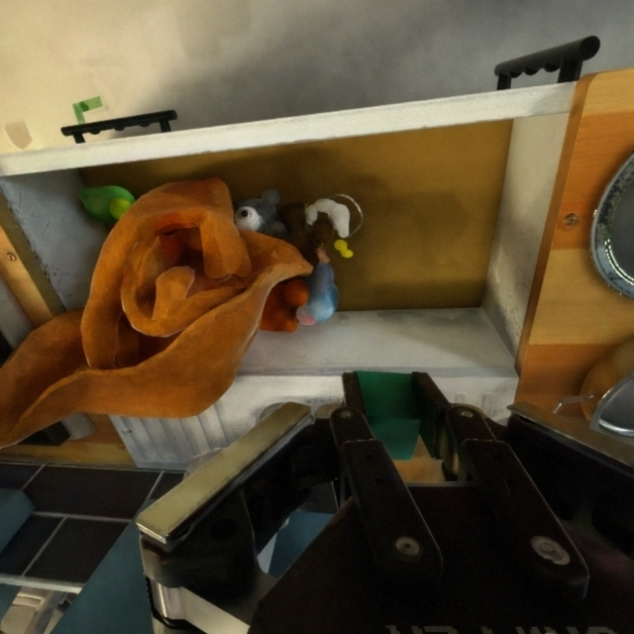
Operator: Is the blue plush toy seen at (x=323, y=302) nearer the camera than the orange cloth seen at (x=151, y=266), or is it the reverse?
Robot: orange cloth
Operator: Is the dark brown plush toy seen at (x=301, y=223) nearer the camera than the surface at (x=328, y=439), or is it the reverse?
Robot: surface at (x=328, y=439)
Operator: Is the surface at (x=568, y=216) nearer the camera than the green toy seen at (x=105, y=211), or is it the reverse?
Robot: surface at (x=568, y=216)
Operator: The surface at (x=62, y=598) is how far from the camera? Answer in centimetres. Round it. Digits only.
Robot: 98
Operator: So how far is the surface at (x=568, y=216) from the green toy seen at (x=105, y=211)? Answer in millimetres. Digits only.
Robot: 299
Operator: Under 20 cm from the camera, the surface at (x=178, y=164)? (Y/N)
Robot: N
